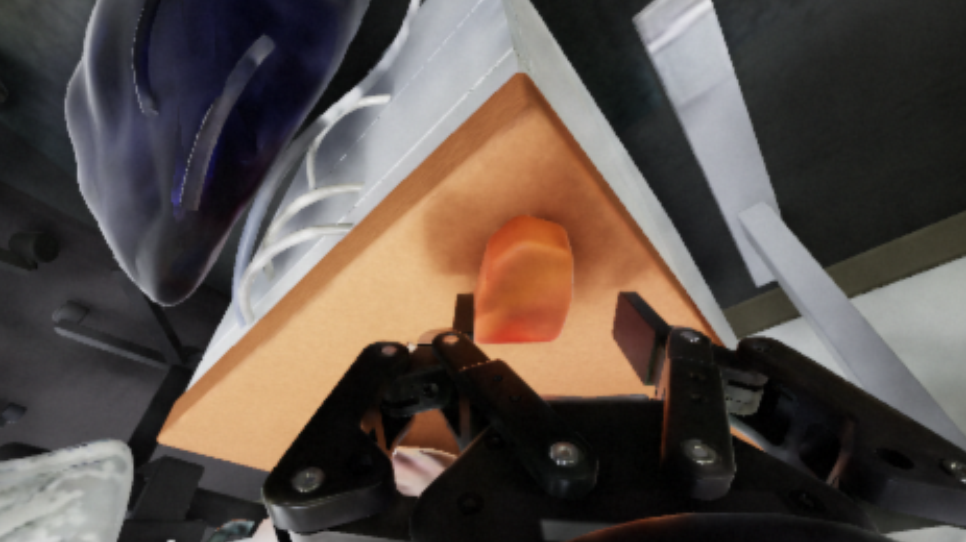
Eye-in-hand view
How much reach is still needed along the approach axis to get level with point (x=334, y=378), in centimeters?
It's 5 centimeters.

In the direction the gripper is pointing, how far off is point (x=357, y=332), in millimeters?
Approximately 36 millimeters.

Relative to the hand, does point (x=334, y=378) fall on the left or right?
I'm going with left.

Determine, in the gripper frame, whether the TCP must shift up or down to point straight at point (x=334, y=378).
Move down.

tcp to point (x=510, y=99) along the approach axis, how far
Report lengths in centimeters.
About 1 centimeter along the axis.

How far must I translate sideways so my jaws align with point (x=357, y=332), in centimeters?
About 9 centimeters to the left, I think.

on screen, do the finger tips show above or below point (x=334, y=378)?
The finger tips appear above point (x=334, y=378) in the frame.

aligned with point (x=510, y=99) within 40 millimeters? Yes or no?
no

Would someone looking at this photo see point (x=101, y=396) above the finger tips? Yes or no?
No.

